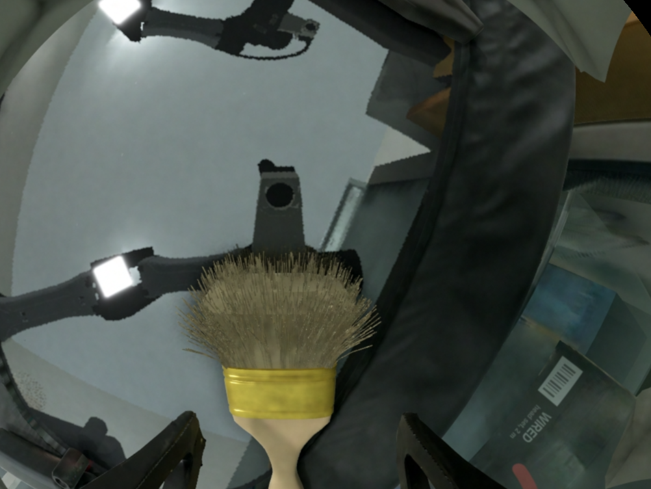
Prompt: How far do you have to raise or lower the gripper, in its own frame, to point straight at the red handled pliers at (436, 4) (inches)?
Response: Up: 6.0 in.

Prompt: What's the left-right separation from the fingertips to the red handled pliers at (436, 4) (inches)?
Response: Right: 2.0 in.

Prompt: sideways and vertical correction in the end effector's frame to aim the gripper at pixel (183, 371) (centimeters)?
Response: Left: 5.8 cm, down: 1.4 cm.

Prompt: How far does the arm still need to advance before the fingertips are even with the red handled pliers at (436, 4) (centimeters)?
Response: 4.3 cm.

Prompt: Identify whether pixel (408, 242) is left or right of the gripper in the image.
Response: Right.

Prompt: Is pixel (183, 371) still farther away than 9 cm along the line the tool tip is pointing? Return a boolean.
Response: False

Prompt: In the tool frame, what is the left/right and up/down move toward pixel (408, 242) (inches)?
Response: Right: 1.8 in, up: 2.0 in.

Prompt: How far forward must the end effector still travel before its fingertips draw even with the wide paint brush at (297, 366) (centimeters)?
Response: 2.8 cm.

